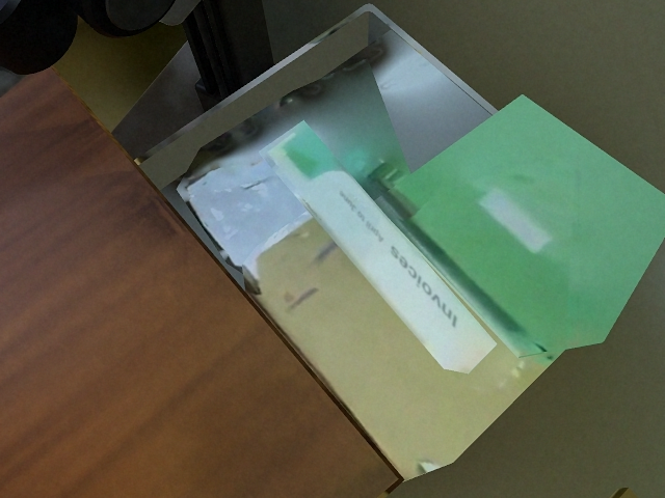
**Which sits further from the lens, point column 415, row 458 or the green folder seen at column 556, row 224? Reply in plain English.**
My answer is the green folder seen at column 556, row 224.

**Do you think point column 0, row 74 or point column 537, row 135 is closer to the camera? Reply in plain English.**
Point column 0, row 74 is closer.

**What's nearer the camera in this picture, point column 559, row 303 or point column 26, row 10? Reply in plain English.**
Point column 26, row 10 is closest.

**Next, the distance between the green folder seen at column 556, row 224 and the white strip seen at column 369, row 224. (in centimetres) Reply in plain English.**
That's roughly 17.6 cm.

